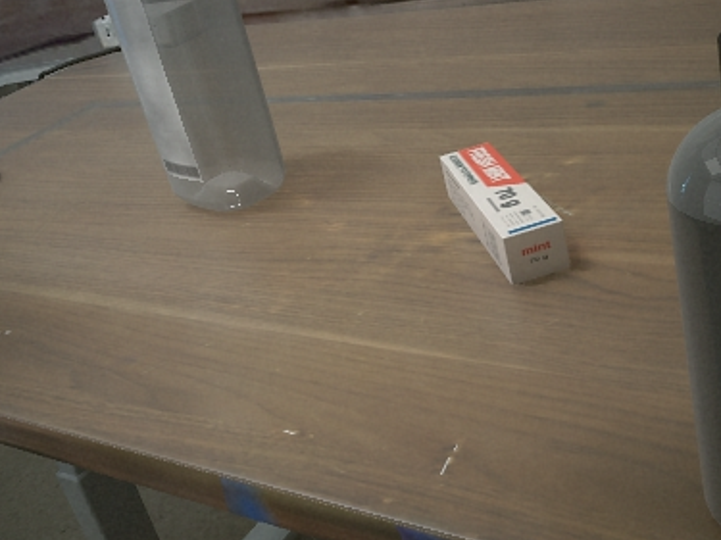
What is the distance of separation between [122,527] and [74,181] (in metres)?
0.702

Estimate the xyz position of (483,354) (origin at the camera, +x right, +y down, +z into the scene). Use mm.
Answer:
(60, 41, 502)

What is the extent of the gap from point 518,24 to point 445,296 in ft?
1.771

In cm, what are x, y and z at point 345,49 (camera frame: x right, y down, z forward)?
(-1.6, -23.7, 110.4)

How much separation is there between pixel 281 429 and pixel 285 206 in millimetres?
280

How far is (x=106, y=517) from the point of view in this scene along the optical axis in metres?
1.436

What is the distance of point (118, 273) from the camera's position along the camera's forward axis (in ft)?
2.320

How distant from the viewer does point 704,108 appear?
70.9 centimetres

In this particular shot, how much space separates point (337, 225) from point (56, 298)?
195mm

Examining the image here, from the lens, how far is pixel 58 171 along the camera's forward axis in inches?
37.72

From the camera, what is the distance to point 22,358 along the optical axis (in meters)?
0.627

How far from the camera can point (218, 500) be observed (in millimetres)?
483

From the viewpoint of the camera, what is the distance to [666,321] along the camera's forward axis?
0.487 m

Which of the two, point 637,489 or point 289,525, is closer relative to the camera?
point 637,489

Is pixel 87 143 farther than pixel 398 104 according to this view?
Yes

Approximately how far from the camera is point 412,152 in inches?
30.48

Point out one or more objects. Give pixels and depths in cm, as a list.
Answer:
- toothpaste box (531, 221): 55.0 cm
- dispenser bottle (220, 125): 71.8 cm

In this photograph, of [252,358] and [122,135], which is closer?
[252,358]
